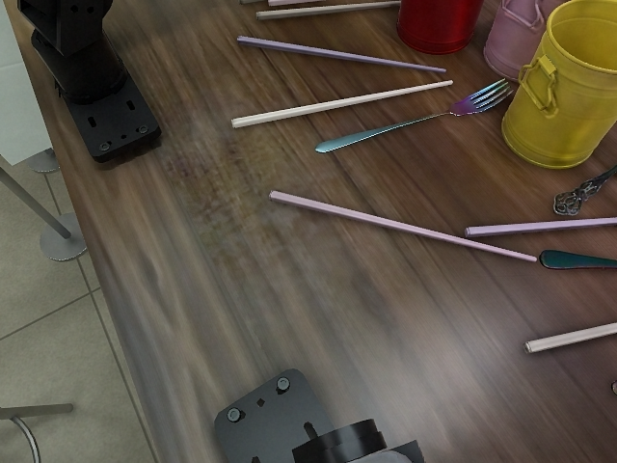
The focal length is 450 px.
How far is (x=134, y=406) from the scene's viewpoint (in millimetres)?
1038

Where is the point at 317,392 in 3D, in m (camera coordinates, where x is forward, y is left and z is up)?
(0.335, -0.007, -0.120)

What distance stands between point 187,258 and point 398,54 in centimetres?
32.3

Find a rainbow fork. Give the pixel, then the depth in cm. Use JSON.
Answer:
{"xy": [338, 142], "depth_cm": 44.3}

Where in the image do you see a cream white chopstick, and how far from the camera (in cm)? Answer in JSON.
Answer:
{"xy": [282, 113], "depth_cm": 45.8}

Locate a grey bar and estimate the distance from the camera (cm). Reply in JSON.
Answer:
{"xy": [48, 410], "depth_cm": 95.5}

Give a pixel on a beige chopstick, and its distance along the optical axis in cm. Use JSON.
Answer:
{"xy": [367, 6], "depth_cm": 53.6}

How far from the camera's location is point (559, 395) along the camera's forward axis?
1.076 ft

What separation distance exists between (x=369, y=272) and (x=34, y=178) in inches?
52.45

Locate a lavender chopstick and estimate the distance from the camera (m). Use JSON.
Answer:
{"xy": [506, 228], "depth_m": 0.386}

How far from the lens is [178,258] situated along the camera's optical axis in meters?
0.391

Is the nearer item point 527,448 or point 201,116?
point 527,448

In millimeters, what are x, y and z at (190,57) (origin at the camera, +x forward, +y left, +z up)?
(512, 135, 199)

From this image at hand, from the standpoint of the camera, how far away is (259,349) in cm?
35.1

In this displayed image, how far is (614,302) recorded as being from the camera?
0.360 metres

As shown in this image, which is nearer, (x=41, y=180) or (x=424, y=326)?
(x=424, y=326)

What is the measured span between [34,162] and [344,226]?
1.319 m

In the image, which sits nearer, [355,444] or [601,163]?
[355,444]

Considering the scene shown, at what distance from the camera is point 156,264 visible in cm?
38.9

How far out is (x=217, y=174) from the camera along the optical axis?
0.433m

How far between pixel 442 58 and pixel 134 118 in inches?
13.19

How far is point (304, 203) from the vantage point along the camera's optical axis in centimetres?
40.5

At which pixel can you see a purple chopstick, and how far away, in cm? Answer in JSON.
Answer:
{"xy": [327, 53], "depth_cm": 49.9}
